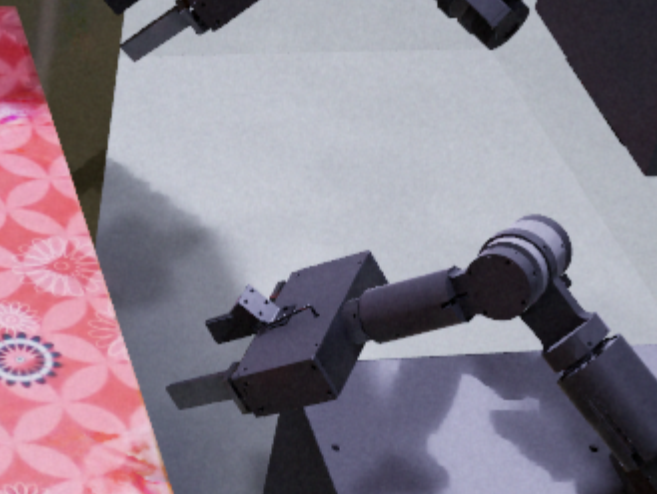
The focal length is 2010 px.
Distance from the spot at (282, 357) to the spot at (234, 139)? Use m.
The Euclidean distance from the spot at (234, 139) to the spot at (282, 357) measures 1.69m.
Work out how far the spot at (282, 357) is from the camera's viewpoint. Use m.
In this image, the depth of the spot at (282, 357) is roughly 1.65m.
Give me the range from the camera to the spot at (304, 235). Use m.
From the viewpoint of this photo, the spot at (304, 235) is 3.14m away.
